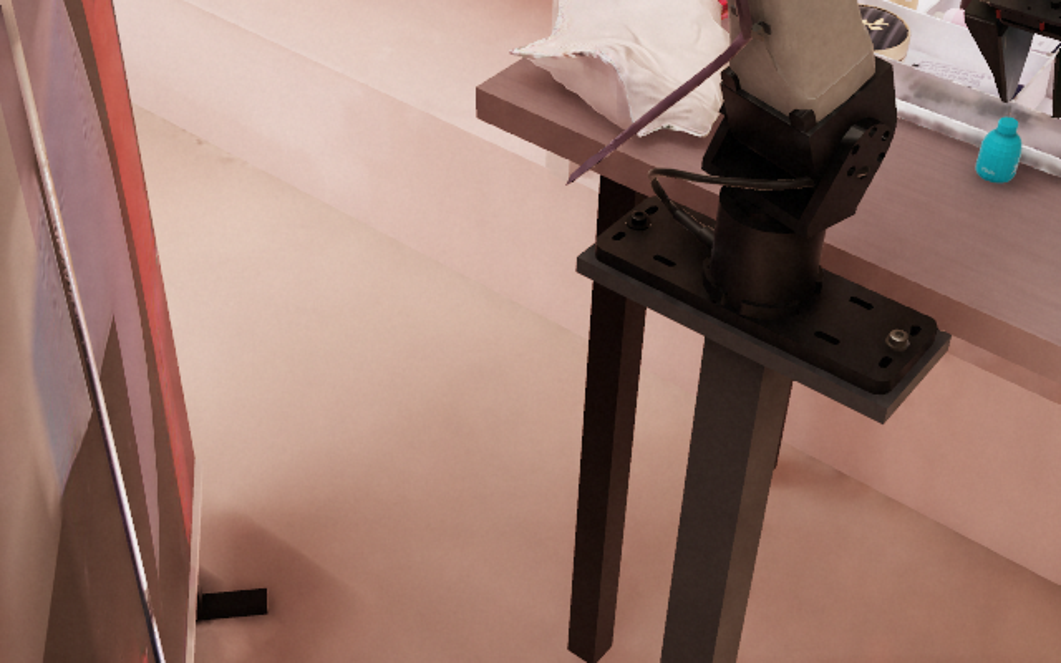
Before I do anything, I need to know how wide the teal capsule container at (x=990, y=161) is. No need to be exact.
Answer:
roughly 0.03 metres
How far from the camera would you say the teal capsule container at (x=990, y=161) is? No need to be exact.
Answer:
roughly 0.96 metres
